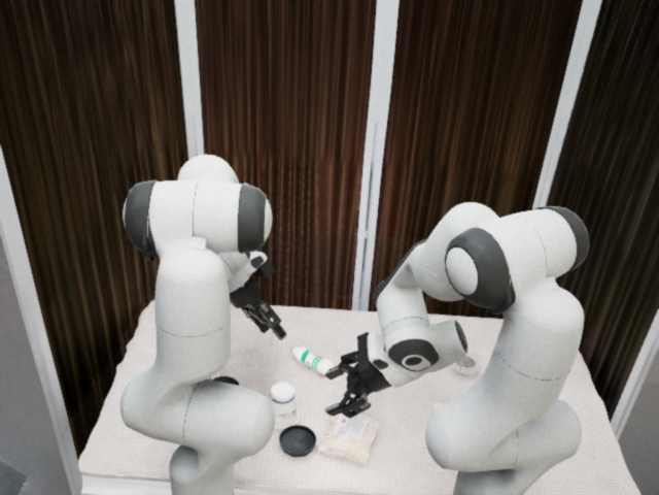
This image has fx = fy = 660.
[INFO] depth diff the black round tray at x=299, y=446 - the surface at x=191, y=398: 0.41 metres
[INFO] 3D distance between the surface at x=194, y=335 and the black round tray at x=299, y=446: 0.61 metres
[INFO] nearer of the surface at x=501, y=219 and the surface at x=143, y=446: the surface at x=501, y=219
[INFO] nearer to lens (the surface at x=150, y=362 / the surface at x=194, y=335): the surface at x=194, y=335
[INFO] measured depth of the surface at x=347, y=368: 1.43 metres
